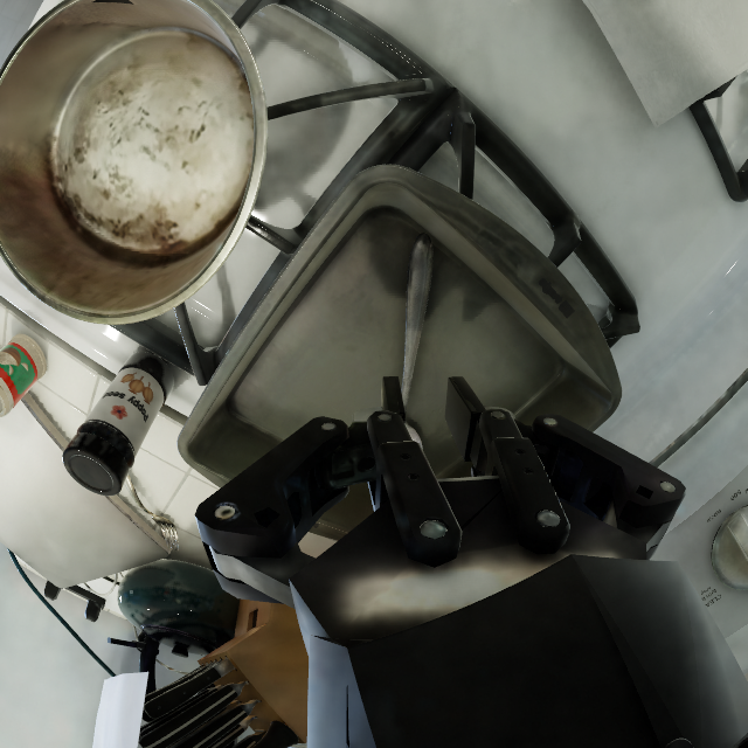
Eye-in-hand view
Give the horizontal offset in the image from the fingertips to pixel x=84, y=102. Answer: 0.182m left
What direction, left or right, puts the gripper in line with the black lid spice bottle seen at x=129, y=427? Answer: left
Do I correct left or right to get aligned with the grate seen at x=452, y=125? Answer: right
which direction should the robot hand go, and how much, to face the metal spoon seen at x=426, y=257 straight on Answer: 0.008m right / 0.058m up
Relative to my gripper, is pixel x=695, y=224 on the left or the right? Answer: right
